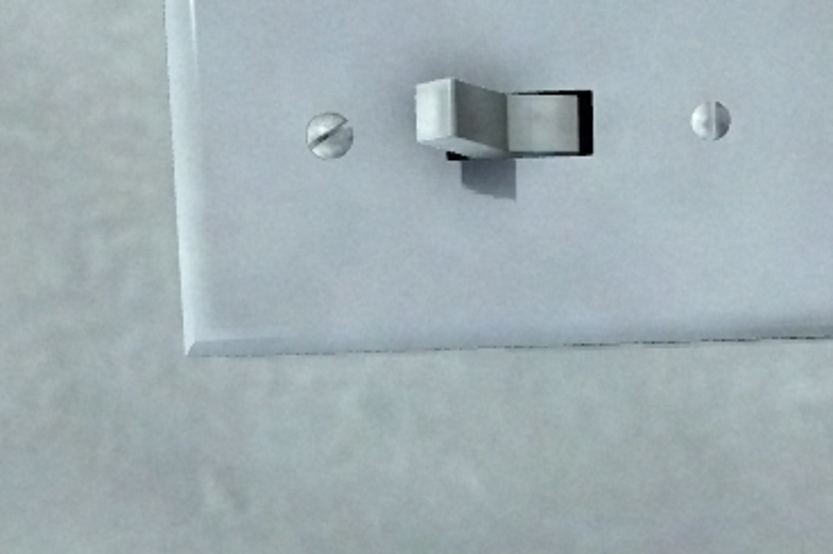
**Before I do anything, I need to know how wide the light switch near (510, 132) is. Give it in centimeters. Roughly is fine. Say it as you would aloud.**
one centimetre

